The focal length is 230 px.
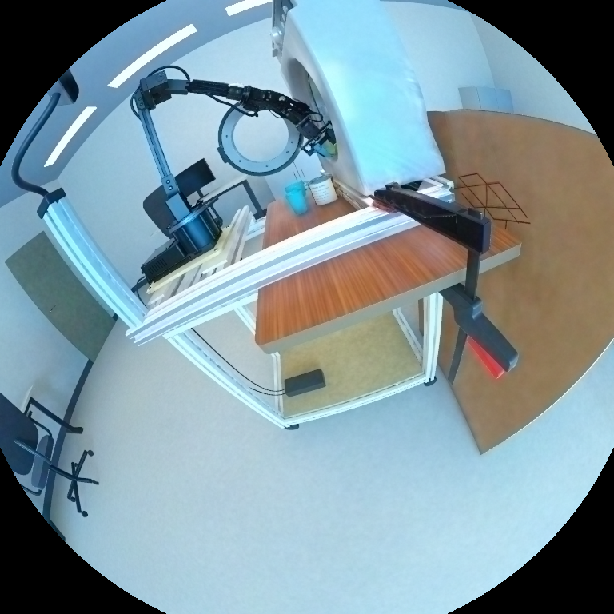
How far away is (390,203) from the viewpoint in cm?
27.6

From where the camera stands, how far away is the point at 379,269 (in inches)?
10.62

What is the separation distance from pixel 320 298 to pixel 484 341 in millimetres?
200

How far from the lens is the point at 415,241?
0.927 ft

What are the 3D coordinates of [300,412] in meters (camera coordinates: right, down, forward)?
(-0.025, 0.397, 0.811)

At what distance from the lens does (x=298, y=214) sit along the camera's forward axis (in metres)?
0.516

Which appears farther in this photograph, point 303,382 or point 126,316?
point 303,382

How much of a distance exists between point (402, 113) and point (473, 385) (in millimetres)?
705

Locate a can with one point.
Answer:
(318,192)

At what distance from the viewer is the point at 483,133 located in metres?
0.200

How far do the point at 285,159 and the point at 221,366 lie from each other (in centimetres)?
60.5

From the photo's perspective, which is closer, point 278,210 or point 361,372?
point 278,210

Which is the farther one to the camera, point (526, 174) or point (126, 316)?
point (126, 316)

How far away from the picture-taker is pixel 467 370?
1.884 feet

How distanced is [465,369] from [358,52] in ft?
2.644

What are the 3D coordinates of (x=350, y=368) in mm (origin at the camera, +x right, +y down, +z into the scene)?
(169, 238, 872)

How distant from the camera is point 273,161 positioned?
575 millimetres

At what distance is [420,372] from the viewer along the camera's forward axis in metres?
0.740
